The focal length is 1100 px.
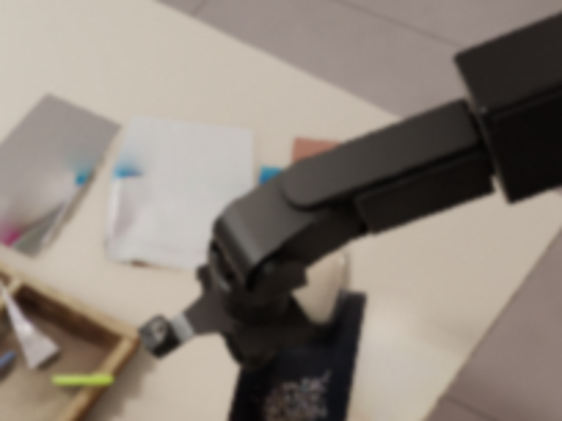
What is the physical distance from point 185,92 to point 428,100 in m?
1.095

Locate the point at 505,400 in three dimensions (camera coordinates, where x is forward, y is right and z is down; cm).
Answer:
(189.2, 36.2, 31.3)

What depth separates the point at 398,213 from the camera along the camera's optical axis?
2.896 ft

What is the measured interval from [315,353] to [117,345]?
0.635ft

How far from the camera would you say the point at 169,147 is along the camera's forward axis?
4.081 feet

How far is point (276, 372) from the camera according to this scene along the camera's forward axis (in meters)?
1.072

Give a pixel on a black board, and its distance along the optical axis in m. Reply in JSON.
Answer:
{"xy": [337, 331], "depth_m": 1.108}

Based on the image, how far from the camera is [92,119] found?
1.262 m

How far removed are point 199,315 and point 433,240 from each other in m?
0.344

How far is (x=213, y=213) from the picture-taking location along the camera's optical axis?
1.190 metres

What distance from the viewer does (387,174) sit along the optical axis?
2.780 ft

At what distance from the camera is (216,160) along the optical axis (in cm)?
123.7

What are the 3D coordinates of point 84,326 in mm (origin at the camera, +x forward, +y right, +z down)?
(1079, -195, 115)

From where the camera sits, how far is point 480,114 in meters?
0.818

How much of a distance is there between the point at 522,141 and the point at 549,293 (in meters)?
1.257

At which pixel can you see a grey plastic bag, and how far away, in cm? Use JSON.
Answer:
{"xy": [31, 174], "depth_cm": 119.3}
